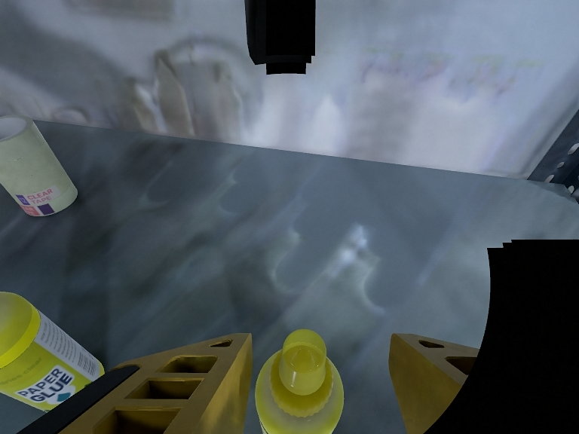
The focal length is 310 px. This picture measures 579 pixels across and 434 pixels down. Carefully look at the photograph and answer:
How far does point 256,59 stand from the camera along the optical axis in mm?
16

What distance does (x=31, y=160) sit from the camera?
9.95 inches

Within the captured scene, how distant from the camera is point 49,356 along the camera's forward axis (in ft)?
0.473

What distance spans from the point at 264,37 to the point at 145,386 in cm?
6.7

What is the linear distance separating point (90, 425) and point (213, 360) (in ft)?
0.101

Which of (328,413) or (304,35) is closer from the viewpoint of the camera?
(304,35)

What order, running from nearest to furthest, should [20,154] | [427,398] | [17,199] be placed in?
[427,398] → [20,154] → [17,199]

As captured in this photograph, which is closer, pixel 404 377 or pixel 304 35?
pixel 304 35

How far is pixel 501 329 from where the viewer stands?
14 millimetres

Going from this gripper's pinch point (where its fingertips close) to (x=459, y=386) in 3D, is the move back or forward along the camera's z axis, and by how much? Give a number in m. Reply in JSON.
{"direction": "back", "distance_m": 0.037}

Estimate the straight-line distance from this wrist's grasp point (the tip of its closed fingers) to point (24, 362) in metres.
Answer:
0.131

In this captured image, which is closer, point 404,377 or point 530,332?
point 530,332

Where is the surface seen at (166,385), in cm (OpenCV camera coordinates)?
(-2.5, 3.4, 6.2)

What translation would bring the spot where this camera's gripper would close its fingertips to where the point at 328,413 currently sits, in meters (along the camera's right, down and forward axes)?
(0.004, 0.024, 0.006)

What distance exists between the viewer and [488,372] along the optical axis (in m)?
0.014

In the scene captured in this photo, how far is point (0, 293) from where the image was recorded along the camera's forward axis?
0.132 meters

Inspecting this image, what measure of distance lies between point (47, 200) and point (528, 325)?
349mm

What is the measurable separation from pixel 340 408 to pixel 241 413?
0.137 feet

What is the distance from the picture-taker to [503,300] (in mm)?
15

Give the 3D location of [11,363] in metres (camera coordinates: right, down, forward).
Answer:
(-0.116, 0.061, 0.129)

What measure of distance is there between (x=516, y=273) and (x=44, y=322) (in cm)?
18.5

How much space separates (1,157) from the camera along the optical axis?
239 millimetres

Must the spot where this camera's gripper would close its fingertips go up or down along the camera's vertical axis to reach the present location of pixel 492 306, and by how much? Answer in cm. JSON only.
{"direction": "up", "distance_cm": 3.7}

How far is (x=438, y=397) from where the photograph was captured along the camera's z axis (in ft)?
0.220

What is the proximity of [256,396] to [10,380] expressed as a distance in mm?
112

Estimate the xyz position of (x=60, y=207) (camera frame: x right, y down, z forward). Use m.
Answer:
(-0.214, -0.009, 0.288)

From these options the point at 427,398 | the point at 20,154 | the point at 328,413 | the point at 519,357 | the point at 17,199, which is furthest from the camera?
the point at 17,199
